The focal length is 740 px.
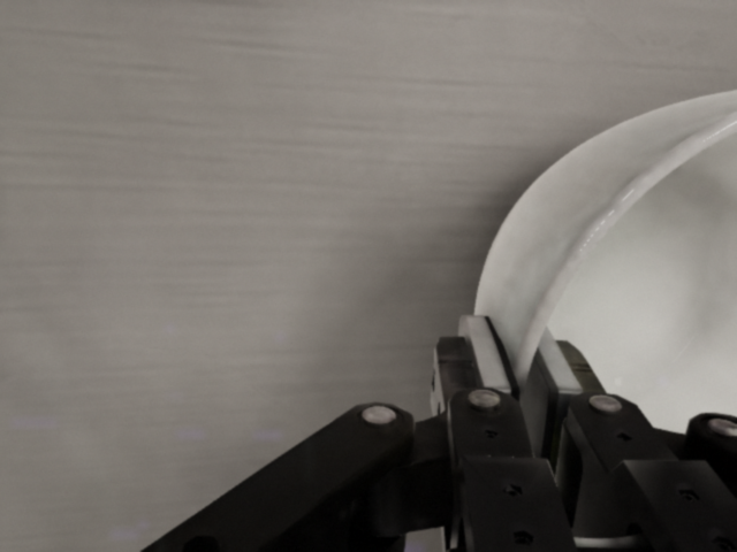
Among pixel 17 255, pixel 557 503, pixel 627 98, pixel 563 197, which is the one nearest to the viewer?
pixel 557 503

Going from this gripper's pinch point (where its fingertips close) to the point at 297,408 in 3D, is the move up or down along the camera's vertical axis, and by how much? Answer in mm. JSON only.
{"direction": "down", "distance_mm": 22}

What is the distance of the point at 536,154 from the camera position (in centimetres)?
21.2

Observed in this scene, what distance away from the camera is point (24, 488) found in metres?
0.212

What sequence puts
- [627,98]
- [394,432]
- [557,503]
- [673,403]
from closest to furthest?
[557,503] < [394,432] < [627,98] < [673,403]

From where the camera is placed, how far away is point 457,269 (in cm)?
21.9

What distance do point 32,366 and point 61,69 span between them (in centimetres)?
7.9

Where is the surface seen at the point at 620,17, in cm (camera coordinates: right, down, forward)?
(6.9, -7.1, 20.3)

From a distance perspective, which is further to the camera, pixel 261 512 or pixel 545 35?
pixel 545 35

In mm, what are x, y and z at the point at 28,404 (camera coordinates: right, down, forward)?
(-93, 35, 203)

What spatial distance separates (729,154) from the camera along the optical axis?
0.665ft

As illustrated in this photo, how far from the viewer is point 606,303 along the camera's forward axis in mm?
228

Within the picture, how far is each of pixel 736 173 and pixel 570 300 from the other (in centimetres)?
5.8

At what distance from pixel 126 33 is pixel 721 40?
16.3 centimetres

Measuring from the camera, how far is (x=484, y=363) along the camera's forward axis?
0.144 meters

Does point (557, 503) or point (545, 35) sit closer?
point (557, 503)

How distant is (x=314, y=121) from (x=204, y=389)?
8.3 cm

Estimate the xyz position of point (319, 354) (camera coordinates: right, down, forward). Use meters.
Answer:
(-0.014, 0.023, 0.219)

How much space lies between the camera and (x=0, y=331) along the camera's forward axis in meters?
0.194

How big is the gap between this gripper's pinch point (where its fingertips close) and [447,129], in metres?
0.066

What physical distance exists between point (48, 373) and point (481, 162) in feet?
0.434

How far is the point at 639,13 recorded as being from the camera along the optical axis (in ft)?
0.669

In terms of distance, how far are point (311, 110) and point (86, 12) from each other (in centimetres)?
5.8

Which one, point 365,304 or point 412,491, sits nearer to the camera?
point 412,491

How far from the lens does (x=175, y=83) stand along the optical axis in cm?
18.3

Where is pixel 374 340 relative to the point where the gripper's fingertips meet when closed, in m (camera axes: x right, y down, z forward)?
(-0.028, 0.001, 0.049)

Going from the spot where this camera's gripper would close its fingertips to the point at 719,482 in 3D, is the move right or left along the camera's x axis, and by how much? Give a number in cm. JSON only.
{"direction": "right", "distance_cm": 1.8}
